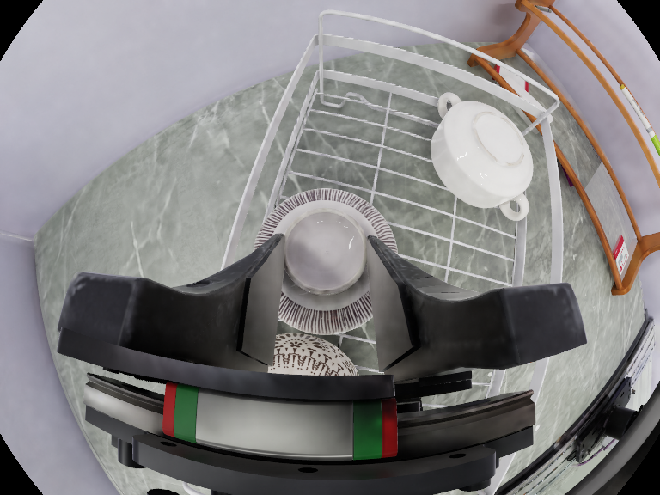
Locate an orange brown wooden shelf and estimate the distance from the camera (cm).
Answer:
[612,198], 27.7 cm

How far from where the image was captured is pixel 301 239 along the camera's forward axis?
151mm

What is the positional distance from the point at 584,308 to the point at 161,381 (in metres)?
0.497

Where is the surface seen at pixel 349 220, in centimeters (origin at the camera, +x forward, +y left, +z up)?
(14.8, -1.1, 1.5)

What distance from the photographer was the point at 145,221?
0.277 m

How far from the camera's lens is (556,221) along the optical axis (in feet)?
0.576

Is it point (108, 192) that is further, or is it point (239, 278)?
point (108, 192)

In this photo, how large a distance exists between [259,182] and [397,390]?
10.50 inches

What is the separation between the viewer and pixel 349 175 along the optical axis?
11.37 inches

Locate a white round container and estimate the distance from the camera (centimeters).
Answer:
(502, 155), 18.9 centimeters

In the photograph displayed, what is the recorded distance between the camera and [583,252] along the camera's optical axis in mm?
279

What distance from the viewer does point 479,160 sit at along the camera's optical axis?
0.192 meters

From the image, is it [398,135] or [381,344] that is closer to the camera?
[381,344]

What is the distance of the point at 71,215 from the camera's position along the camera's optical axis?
0.911 ft

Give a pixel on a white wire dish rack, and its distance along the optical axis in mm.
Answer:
(471, 77), 196 mm

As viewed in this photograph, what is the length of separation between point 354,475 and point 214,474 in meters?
0.017

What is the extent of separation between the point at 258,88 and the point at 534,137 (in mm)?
438

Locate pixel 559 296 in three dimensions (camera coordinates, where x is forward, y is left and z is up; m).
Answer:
(0.033, -0.040, -0.009)

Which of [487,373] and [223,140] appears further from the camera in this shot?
[223,140]

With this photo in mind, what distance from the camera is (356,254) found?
0.149 metres
